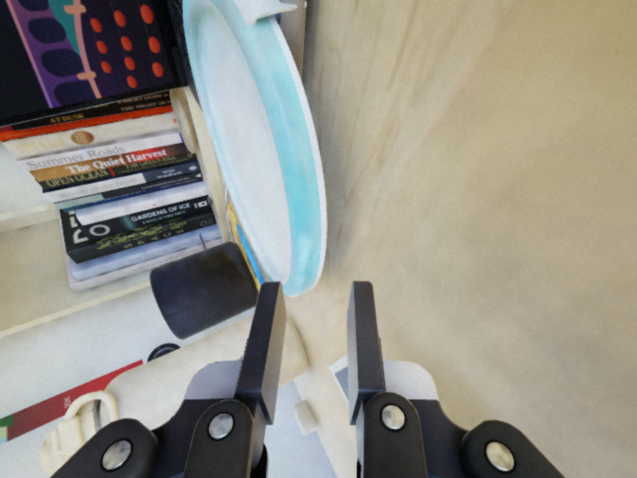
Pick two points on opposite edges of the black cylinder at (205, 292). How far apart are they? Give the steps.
Real size ≈ 13.0 cm
Opposite edges: (189, 255), (219, 322)
Apparent size = sqrt((219 - 189)^2 + (322 - 255)^2) = 73 px
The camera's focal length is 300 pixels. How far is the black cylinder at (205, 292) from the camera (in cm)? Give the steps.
Distance from the camera = focal length * real size / apparent size = 300 * 13.0 / 73 = 53.4 cm
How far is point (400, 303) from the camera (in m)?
0.125
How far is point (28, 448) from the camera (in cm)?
50.4
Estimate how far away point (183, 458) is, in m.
0.060
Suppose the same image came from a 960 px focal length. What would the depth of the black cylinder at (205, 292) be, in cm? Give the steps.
Distance from the camera = focal length * real size / apparent size = 960 * 13.0 / 73 = 171.0 cm
